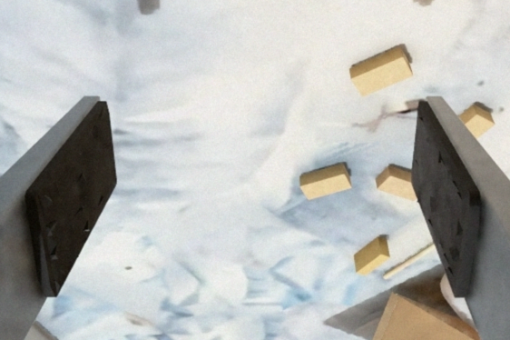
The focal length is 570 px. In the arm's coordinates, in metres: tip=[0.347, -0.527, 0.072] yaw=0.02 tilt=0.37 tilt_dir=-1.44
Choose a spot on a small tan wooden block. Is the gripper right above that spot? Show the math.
Small tan wooden block: pixel (380, 76)
Going straight down, the gripper lands at: (262, 15)
Error right in the picture ≈ 0.041 m
Error up in the picture ≈ -0.023 m
Picture right, in the arm's axes = (cos(yaw), sin(yaw)) = (cos(0.02), sin(0.02)) = (1.000, 0.020)
Picture up, in the arm's axes = (-sin(yaw), cos(yaw)) = (-0.020, 1.000)
Move = error right * picture right + error up * picture up = 0.041 * (1.000, 0.020) + (-0.023) * (-0.020, 1.000) = (0.041, -0.022) m
Goal = tip + move = (0.347, -0.527) + (0.041, -0.022) = (0.388, -0.549) m
Distance to move = sqrt(0.041^2 + (-0.022)^2) = 0.047 m
Lined up (within 0.02 m)? 0.047 >= 0.02, so no
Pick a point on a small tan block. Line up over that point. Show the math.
Small tan block: pixel (367, 258)
Going straight down, the gripper lands at: (262, 15)
Error right in the picture ≈ 0.047 m
Error up in the picture ≈ -0.140 m
Picture right, in the arm's axes = (cos(yaw), sin(yaw)) = (cos(0.02), sin(0.02)) = (1.000, 0.020)
Picture up, in the arm's axes = (-sin(yaw), cos(yaw)) = (-0.020, 1.000)
Move = error right * picture right + error up * picture up = 0.047 * (1.000, 0.020) + (-0.140) * (-0.020, 1.000) = (0.050, -0.139) m
Goal = tip + move = (0.347, -0.527) + (0.050, -0.139) = (0.397, -0.666) m
Distance to move = sqrt(0.050^2 + (-0.139)^2) = 0.148 m
Lined up before moving (within 0.02 m)? 0.148 >= 0.02, so no
